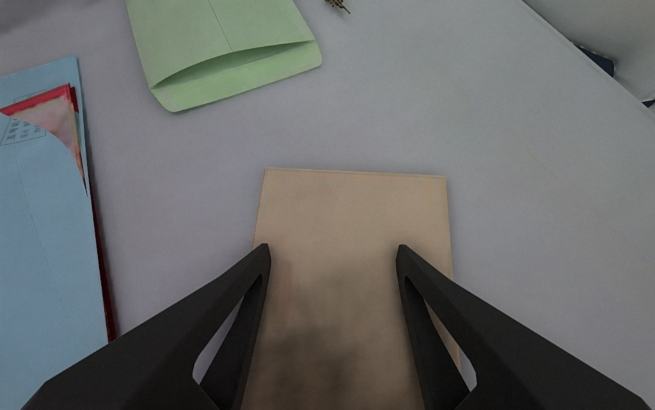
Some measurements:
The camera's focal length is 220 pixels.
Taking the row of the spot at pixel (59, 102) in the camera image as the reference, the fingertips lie below it.
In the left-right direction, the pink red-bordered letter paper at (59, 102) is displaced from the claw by 17.7 centimeters to the left.
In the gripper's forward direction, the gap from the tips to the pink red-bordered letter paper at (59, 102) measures 6.9 centimeters.
